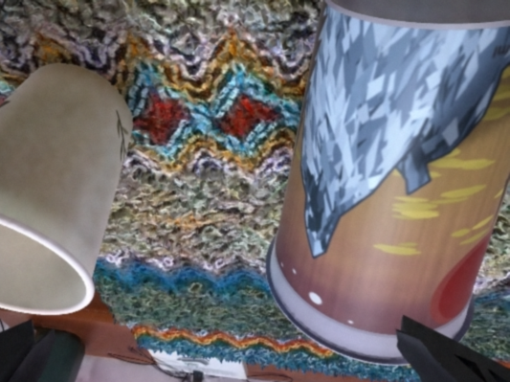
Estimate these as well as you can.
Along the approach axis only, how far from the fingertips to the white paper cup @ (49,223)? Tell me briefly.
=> Roughly 3.8 cm ahead of the tips.
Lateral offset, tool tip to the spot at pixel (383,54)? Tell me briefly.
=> Roughly 3.8 cm right.
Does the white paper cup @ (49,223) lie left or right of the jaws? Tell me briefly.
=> Going by the photo, left.
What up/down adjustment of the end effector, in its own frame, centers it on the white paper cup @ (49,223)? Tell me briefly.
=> Jog 0.6 cm up.
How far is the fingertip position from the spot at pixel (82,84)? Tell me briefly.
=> Roughly 12.0 cm.
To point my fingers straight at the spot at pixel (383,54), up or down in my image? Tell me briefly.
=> Shift up, then it points at the spot at pixel (383,54).
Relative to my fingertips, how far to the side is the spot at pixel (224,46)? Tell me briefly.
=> My estimate is 0.4 cm right.
